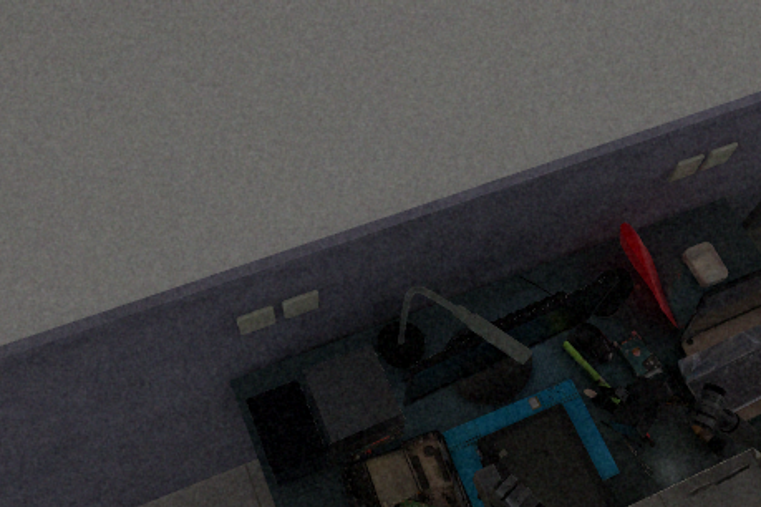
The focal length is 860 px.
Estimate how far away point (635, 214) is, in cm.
229.5
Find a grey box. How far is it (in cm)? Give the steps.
Position in the image: (367, 403)
Opposite edges: (336, 358), (372, 450)
Apparent size = √((372 - 336)² + (450 - 358)²) = 99 px
Physical size ≈ 23.3 cm
Depth = focal length · physical size / apparent size = 860 · 23.3 / 99 = 202.4 cm
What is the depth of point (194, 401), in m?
2.121
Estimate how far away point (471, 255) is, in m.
2.055
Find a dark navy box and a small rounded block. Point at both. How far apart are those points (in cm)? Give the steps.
Dark navy box: pixel (287, 413), depth ≈ 193.6 cm
Small rounded block: pixel (708, 275), depth ≈ 233.5 cm
Difference across the image ≈ 110.9 cm
Depth difference = 233.5 - 193.6 = 39.9 cm
Distance = √(difference across the image² + depth difference²) = √(110.9² + 39.9²) = 117.9 cm
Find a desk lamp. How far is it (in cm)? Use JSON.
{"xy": [398, 338], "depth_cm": 212.7}
